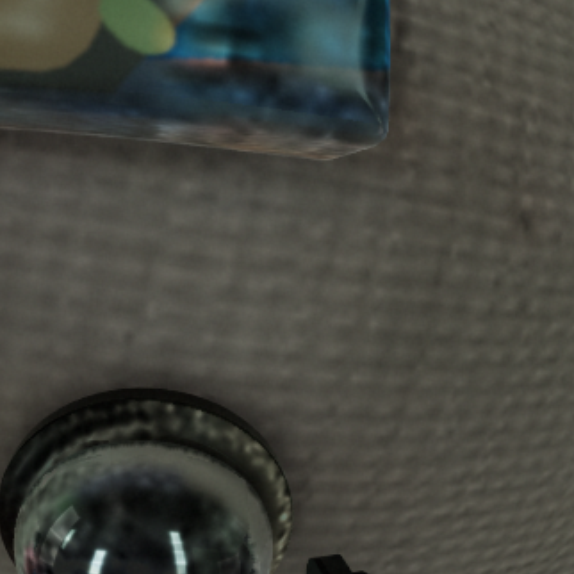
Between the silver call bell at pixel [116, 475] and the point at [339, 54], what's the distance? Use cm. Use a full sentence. Between the silver call bell at pixel [116, 475] and the point at [339, 54], the distance is 9.9 cm.
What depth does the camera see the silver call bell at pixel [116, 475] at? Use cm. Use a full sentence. In this image, the depth of the silver call bell at pixel [116, 475] is roughly 10.5 cm.
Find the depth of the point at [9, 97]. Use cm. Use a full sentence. The point at [9, 97] appears at a camera distance of 8.0 cm.
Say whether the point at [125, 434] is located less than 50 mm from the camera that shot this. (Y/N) N
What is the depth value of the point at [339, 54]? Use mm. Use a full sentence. The point at [339, 54] is at a depth of 90 mm.
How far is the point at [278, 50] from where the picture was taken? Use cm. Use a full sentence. Measured from the camera, the point at [278, 50] is 8.7 cm away.
